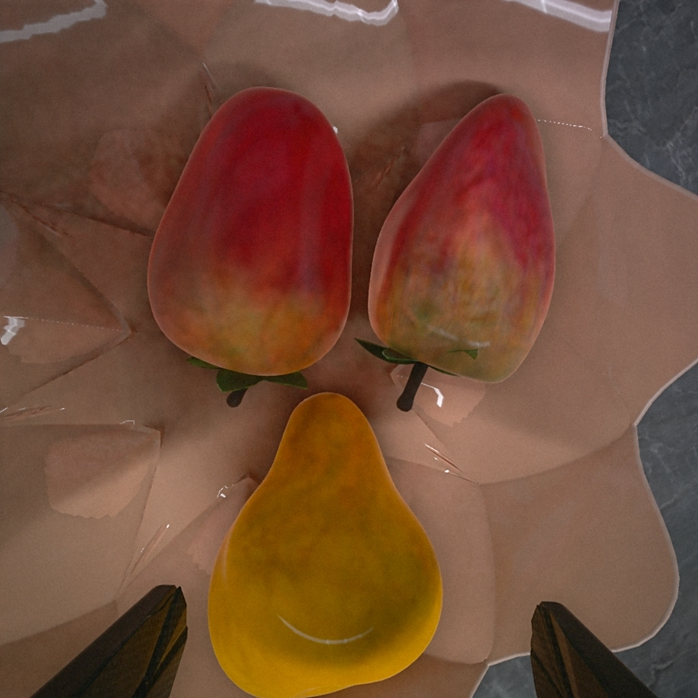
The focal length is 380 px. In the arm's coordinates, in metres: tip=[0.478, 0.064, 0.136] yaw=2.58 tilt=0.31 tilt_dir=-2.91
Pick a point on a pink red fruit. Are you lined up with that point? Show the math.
Pink red fruit: pixel (479, 189)
Where the gripper would land: (325, 507)
Gap right in the picture ≈ 0.027 m
Gap up in the picture ≈ 0.098 m
Picture right, in the arm's axes = (cos(yaw), sin(yaw)) = (cos(2.58), sin(2.58)) = (-0.846, 0.533)
Picture up, in the arm's axes = (-sin(yaw), cos(yaw)) = (-0.533, -0.846)
Move = gap right × picture right + gap up × picture up = 0.027 × (-0.846, 0.533) + 0.098 × (-0.533, -0.846) = (-0.075, -0.069) m
New position = tip + move = (0.478, 0.064) + (-0.075, -0.069) = (0.403, -0.005) m
Length of the move = √((-0.075)² + (-0.069)²) = 0.102 m
Lined up (within 0.02 m)? 0.102 ≥ 0.02, so no
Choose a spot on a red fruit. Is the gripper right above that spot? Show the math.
Red fruit: pixel (248, 215)
Where the gripper would land: (325, 507)
Gap right in the picture ≈ -0.024 m
Gap up in the picture ≈ 0.091 m
Picture right, in the arm's axes = (cos(yaw), sin(yaw)) = (cos(2.58), sin(2.58)) = (-0.846, 0.533)
Picture up, in the arm's axes = (-sin(yaw), cos(yaw)) = (-0.533, -0.846)
Move = gap right × picture right + gap up × picture up = -0.024 × (-0.846, 0.533) + 0.091 × (-0.533, -0.846) = (-0.028, -0.090) m
New position = tip + move = (0.478, 0.064) + (-0.028, -0.090) = (0.450, -0.026) m
Length of the move = √((-0.028)² + (-0.090)²) = 0.094 m
Lined up (within 0.02 m)? 0.094 ≥ 0.02, so no
